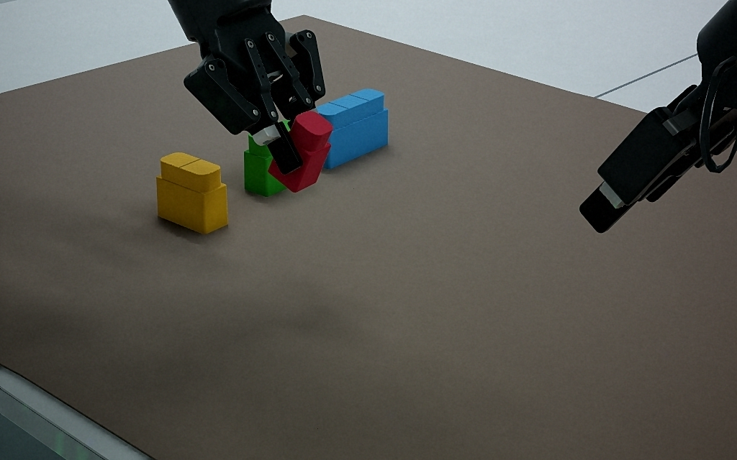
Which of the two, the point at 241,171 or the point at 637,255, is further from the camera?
the point at 241,171

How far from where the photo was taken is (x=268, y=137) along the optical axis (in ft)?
3.365

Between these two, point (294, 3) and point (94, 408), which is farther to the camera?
point (294, 3)

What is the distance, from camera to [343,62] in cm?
162.8

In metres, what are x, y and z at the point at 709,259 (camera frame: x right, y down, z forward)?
(0.292, 0.025, 1.149)

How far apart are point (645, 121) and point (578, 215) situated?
50.6 cm

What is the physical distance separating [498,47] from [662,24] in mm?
256

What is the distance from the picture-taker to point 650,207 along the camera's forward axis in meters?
1.247

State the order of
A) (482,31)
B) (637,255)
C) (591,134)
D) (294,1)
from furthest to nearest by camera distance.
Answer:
(294,1) → (482,31) → (591,134) → (637,255)

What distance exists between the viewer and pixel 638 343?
101.6 cm

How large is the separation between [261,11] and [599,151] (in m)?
0.458

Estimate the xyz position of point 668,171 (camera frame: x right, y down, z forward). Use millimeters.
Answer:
(172, -34, 768)

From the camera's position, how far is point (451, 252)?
1.153 meters

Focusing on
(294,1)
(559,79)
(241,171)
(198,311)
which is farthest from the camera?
(294,1)

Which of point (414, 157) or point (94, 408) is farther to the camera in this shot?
point (414, 157)

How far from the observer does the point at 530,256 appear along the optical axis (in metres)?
1.148

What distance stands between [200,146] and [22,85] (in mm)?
294

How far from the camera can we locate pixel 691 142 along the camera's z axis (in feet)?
2.375

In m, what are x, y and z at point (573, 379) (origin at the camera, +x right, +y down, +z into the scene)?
(0.147, 0.108, 0.966)

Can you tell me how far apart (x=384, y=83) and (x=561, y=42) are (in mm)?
290

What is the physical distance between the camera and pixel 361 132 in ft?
4.401

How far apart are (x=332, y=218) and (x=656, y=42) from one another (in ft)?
2.286

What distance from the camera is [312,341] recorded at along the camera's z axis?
3.314ft
